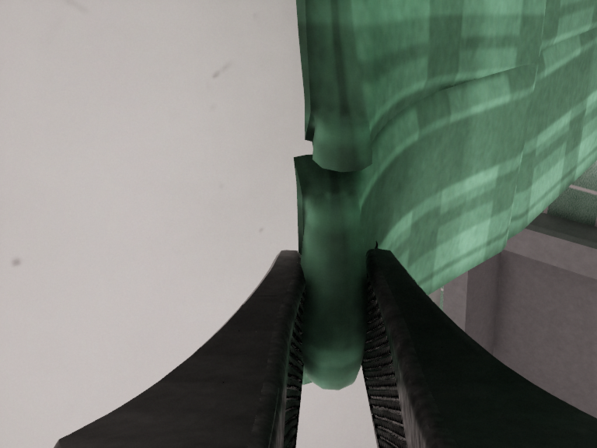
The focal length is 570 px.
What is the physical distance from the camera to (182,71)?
0.29 meters

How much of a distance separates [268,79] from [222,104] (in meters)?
0.04

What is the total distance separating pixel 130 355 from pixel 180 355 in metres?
0.04

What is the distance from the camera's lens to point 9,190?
247 millimetres

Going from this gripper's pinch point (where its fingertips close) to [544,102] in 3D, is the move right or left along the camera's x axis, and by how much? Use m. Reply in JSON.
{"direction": "right", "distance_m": 0.070}

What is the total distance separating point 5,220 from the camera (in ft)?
0.82

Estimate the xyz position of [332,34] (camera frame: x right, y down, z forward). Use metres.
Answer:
(0.007, -0.036, 0.109)

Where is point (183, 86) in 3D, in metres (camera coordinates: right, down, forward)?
(-0.059, -0.070, 0.291)

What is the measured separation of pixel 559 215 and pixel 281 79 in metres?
0.25

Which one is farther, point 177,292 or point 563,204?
point 563,204

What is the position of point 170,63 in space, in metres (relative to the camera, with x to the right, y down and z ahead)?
(-0.064, -0.080, 0.282)

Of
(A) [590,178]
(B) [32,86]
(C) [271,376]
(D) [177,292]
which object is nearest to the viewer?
(C) [271,376]

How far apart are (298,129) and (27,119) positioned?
0.542 feet

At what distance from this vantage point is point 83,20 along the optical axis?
0.808 ft

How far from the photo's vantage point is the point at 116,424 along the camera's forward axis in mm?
60

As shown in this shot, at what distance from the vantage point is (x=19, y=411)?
0.28 metres

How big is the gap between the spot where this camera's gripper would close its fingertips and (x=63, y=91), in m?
0.18

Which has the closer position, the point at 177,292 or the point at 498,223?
the point at 498,223

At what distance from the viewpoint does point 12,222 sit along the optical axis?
0.828ft

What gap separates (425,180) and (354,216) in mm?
49

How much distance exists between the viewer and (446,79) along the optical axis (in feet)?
0.47

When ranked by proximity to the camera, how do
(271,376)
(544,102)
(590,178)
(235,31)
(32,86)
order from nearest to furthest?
(271,376)
(544,102)
(32,86)
(235,31)
(590,178)

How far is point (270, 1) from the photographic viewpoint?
0.31m

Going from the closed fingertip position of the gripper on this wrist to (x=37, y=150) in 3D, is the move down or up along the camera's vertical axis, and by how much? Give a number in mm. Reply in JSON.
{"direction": "up", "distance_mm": 46}

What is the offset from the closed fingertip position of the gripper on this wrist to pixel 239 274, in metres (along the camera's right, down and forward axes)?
(-0.046, 0.019, 0.241)

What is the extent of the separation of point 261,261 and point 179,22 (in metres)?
0.16
